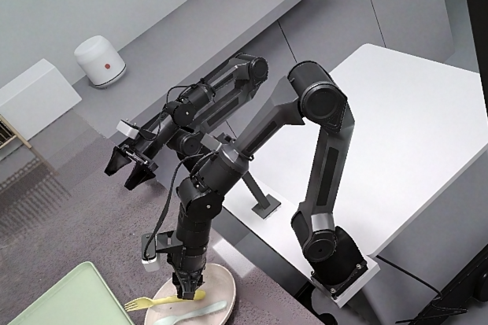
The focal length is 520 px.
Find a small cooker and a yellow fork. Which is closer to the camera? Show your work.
Small cooker: at (92, 64), depth: about 189.5 cm
Yellow fork: at (147, 303), depth: about 101.6 cm
Compare the depths: 101.6 < 189.5
Closer to the camera: yellow fork
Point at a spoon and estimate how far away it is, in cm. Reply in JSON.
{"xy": [218, 305], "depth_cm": 97.0}
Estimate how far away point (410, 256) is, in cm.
135.1
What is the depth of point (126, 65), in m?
2.049
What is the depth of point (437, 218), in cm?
134.6
